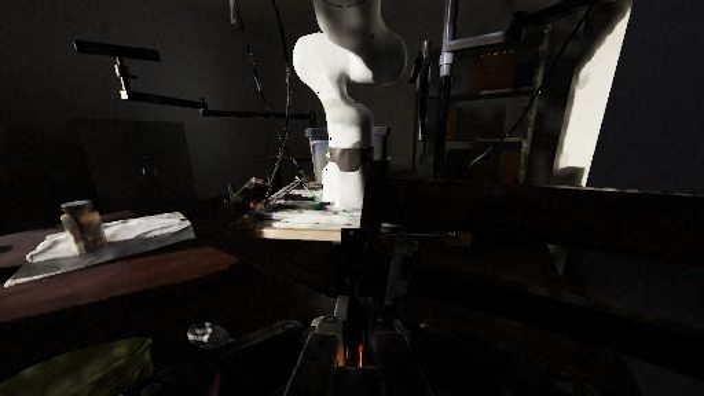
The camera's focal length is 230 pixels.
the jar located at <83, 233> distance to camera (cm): 48
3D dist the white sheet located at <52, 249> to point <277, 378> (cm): 74
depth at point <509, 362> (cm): 7
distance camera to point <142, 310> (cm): 33
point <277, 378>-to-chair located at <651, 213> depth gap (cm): 13
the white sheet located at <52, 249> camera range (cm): 50
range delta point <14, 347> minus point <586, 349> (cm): -81
